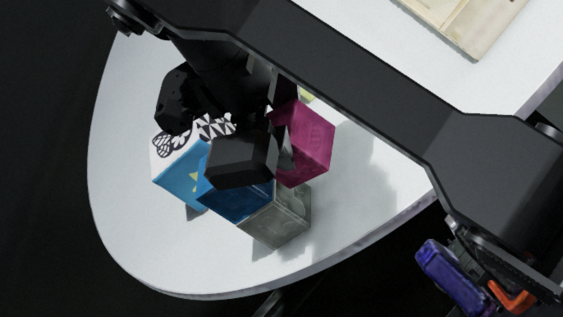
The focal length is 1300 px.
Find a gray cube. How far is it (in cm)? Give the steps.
Location: (272, 217)
Edges: (259, 242), (307, 184)
Apparent size = √((307 - 259)² + (242 - 184)²) = 75 px
Physical size ≈ 7.7 cm
Depth = focal length · physical size / apparent size = 1300 · 7.7 / 75 = 133.5 cm
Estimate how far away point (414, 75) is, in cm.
129.2
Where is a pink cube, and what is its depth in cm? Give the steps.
Location: (299, 125)
Edges: (298, 100), (307, 180)
Apparent size = √((307 - 298)² + (180 - 100)²) = 81 px
Physical size ≈ 7.7 cm
Depth = focal length · physical size / apparent size = 1300 · 7.7 / 81 = 123.6 cm
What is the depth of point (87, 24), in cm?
220.9
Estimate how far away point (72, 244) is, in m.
2.39
